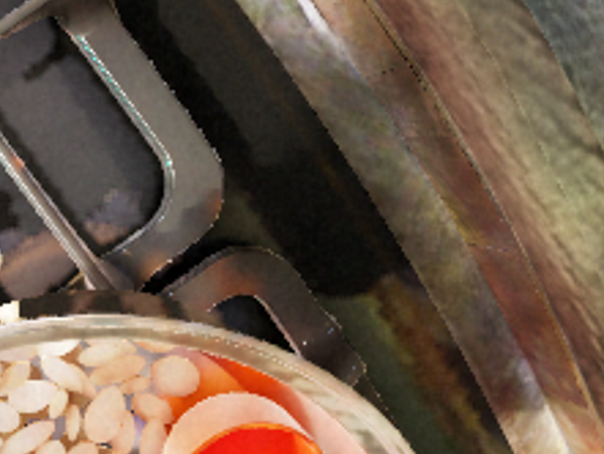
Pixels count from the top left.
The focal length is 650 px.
[request] Tell me the distance from the camera to the orange cup seen at (x=250, y=452). Round it.
[reply] Looks like 23 centimeters.
[request] Camera-to-point at (x=50, y=149) range? Round it.
[reply] Depth: 25 centimeters.
[request] Depth-wise, the point at (x=170, y=220) or the point at (x=97, y=299): which comes first?
[reply] The point at (x=97, y=299) is nearer the lens.
[request] Is the point at (x=422, y=181) farther from the camera than the point at (x=53, y=433)?
[reply] yep
[request] Please verify whether the lens is less than 10 centimeters from the point at (x=118, y=384).
[reply] nope
